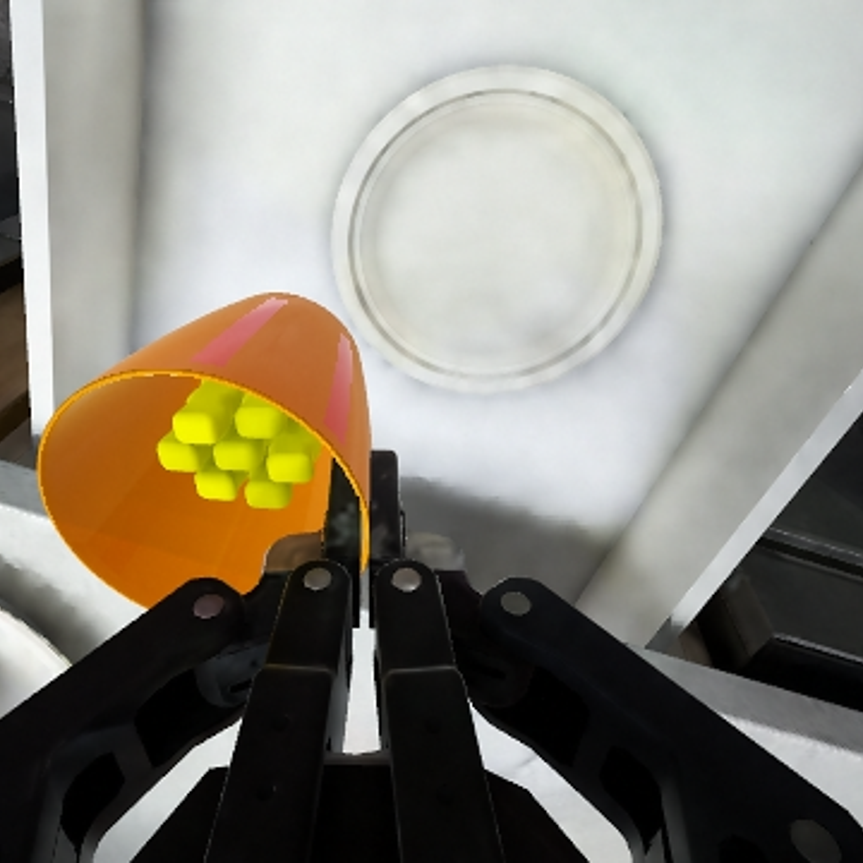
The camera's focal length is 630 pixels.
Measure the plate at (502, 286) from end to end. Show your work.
Real size ≈ 17.5 cm
Endpoints: (376, 351), (617, 110)
Apparent size = √((617 - 376)² + (351 - 110)²) = 341 px
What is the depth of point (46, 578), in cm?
31.8
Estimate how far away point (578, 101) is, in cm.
30.2
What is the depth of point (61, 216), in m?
0.30
